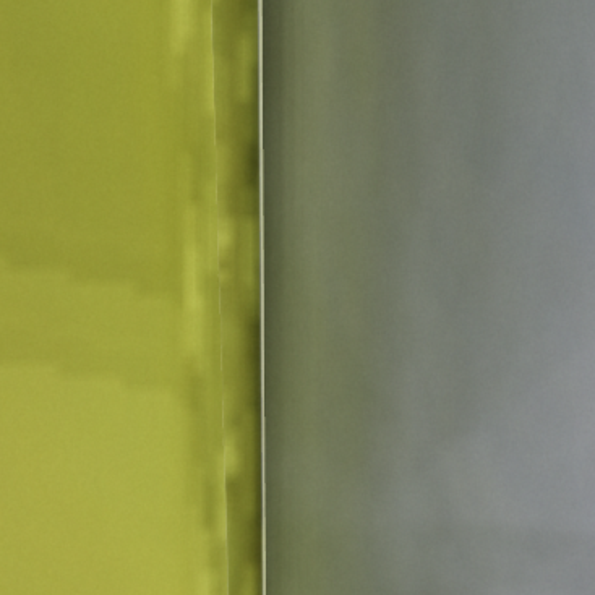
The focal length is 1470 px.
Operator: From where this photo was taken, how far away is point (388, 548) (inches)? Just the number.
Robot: 4.3
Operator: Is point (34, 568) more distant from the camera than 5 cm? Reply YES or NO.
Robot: YES
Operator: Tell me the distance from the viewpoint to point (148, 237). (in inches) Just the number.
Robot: 3.7
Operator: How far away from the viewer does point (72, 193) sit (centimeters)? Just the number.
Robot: 9.3
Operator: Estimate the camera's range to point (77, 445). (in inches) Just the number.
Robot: 4.2
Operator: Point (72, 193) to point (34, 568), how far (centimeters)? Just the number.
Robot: 3.7
